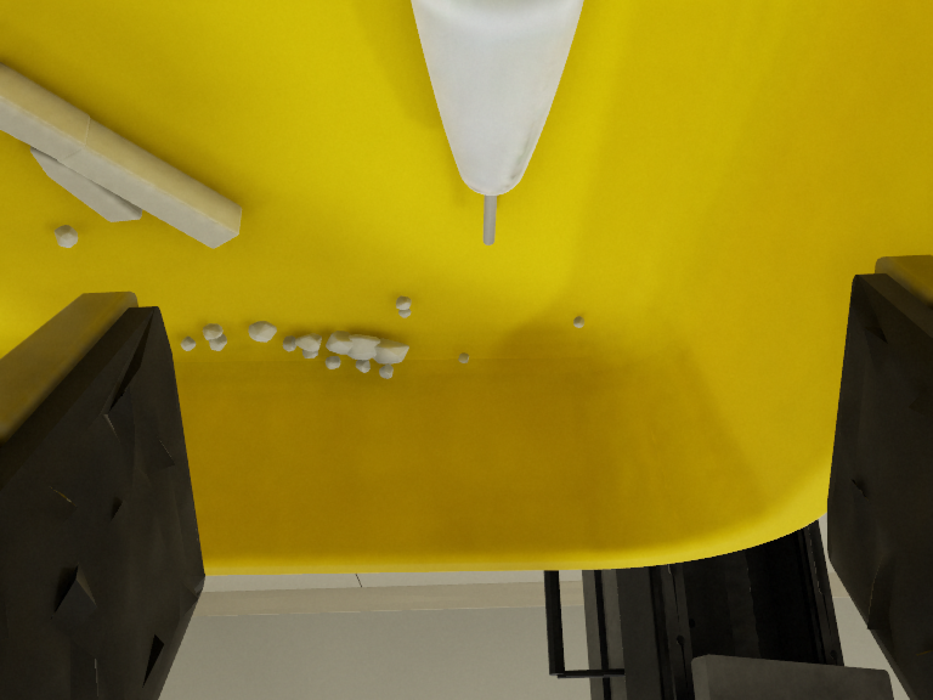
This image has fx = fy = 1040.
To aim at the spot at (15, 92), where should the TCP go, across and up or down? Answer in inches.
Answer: left by 2.3 inches; up by 0.7 inches
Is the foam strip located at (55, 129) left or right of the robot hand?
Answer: left
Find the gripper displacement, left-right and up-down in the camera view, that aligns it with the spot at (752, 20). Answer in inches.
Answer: right by 1.2 inches; up by 1.0 inches
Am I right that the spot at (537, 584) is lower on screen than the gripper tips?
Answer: yes
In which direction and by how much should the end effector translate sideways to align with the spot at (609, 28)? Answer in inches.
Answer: right by 0.5 inches
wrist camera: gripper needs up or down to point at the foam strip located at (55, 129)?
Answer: up
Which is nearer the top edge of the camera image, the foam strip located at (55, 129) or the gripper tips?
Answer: the foam strip located at (55, 129)
